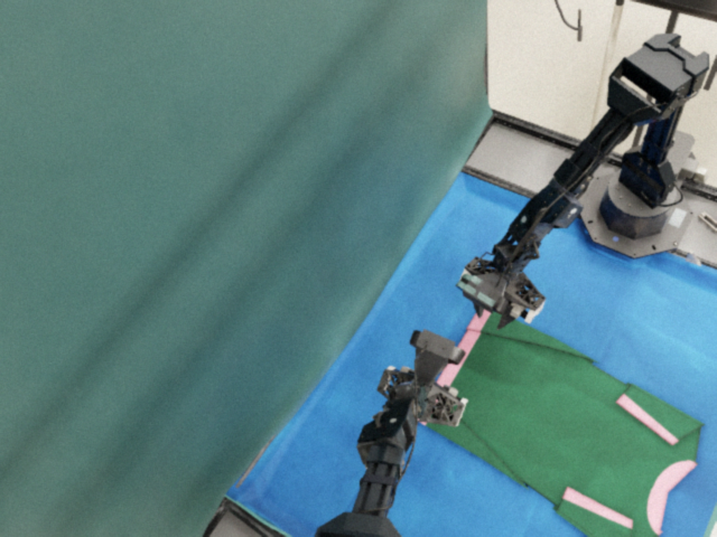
> Work out how far pixel (425, 443) is from the camera's viewpoint.
Options: 608 mm | 1189 mm
1189 mm
> Which sits further from the lens, pixel (655, 139) or pixel (711, 254)?
Options: pixel (711, 254) | pixel (655, 139)
pixel (711, 254)
> Under 600 mm from the camera, pixel (570, 497)?
Options: Yes | No
No
> Please compute the straight-line distance between pixel (244, 157) and pixel (425, 443).
Options: 357 mm | 1214 mm | 658 mm
658 mm
> How much distance lies between pixel (711, 254) and pixel (570, 497), point to point?
Options: 1015 mm | 565 mm
565 mm
